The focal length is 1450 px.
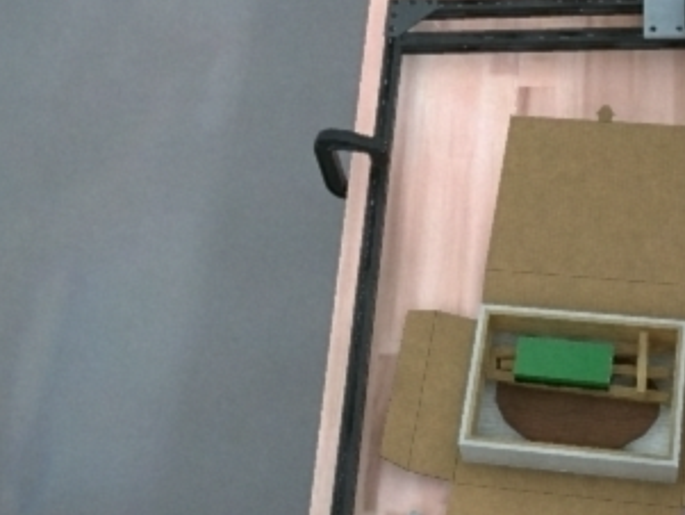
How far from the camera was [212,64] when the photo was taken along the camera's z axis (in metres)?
2.84

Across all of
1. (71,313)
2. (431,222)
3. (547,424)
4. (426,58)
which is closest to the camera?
(547,424)

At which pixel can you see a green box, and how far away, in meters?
(581, 361), 1.417 meters

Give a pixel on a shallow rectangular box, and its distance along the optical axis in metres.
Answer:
(481, 415), 1.440 metres

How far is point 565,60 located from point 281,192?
1.07 metres

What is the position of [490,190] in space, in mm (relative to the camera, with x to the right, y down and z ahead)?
(162, -74, 1582)

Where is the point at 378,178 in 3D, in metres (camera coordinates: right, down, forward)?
(0.040, -0.087, 1.598)

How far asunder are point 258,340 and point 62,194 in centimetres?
51.3

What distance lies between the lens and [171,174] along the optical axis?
2717 mm

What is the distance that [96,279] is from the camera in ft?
8.61

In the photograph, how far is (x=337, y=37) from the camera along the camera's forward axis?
111.01 inches

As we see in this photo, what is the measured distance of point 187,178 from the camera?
2.71 m

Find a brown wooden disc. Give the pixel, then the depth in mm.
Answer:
[545,418], 1422 mm

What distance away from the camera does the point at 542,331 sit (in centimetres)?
146.5

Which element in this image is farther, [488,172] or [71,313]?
[71,313]

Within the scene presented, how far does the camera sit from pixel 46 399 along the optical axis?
8.250 ft

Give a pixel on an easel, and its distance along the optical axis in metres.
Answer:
(626, 349), 1.436 metres

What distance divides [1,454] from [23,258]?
385 millimetres

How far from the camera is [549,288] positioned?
148.9 cm

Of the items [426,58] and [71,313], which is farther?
[71,313]

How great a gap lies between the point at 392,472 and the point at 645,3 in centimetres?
62.3
